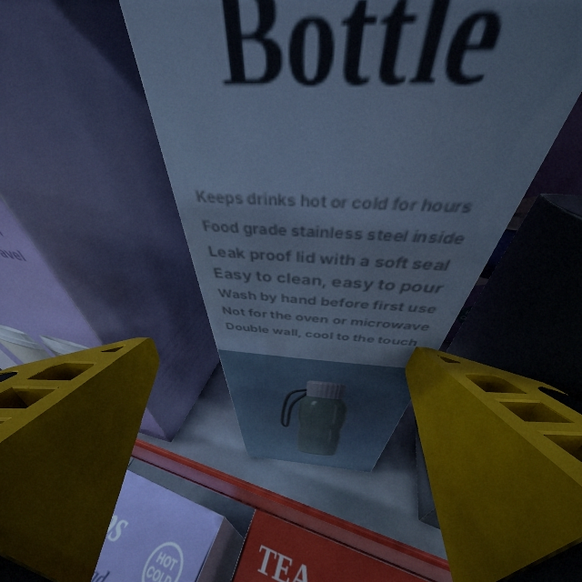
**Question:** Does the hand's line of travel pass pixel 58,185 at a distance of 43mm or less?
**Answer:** no

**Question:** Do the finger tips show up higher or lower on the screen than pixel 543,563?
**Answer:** higher

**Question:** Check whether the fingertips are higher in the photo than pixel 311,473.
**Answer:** yes

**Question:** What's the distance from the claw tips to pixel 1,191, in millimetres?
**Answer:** 101mm

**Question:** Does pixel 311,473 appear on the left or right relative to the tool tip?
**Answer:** right

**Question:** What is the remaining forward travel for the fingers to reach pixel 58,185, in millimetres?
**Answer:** 26mm

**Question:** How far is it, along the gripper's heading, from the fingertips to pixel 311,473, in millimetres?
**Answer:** 9mm

